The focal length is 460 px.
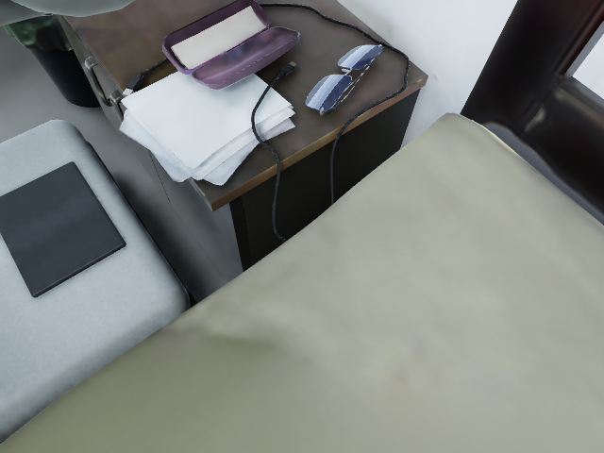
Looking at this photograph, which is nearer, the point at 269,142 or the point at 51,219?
the point at 269,142

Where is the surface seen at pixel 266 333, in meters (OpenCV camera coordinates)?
(-0.025, 0.075, 0.321)

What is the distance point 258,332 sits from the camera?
1.055 ft

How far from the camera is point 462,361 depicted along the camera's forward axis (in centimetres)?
31.5

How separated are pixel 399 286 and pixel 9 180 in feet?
2.357

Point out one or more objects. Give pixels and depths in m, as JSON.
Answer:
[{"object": "purple glasses case", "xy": [226, 70], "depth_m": 0.547}, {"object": "white paper", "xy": [173, 169], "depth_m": 0.486}, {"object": "blue tinted glasses", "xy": [333, 87], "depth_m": 0.534}]

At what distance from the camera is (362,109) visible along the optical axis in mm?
540

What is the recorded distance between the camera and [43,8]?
0.406ft

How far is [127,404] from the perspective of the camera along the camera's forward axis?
29.7 cm

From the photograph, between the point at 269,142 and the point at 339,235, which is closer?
the point at 339,235

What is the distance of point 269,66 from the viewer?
0.569 m

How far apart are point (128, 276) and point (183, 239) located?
253 mm

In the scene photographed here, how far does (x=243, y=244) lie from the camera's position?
598 mm

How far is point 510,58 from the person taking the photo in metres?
0.371

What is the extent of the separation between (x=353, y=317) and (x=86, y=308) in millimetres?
491

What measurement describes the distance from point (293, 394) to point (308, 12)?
512mm

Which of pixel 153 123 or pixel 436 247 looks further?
pixel 153 123

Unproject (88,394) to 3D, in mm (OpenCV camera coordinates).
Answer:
(-141, 111, 303)
